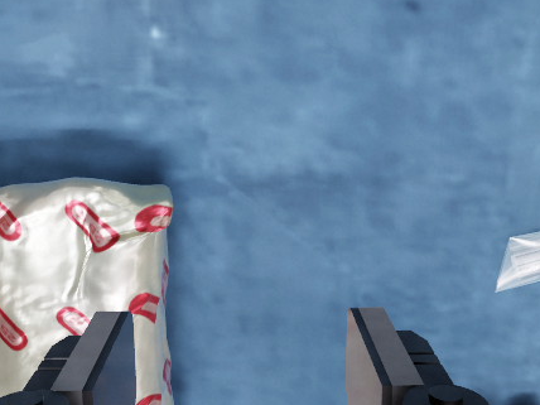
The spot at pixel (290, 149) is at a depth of 10.6 inches.
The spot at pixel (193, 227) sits 11.0 inches from the camera.
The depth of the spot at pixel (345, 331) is 11.6 inches.
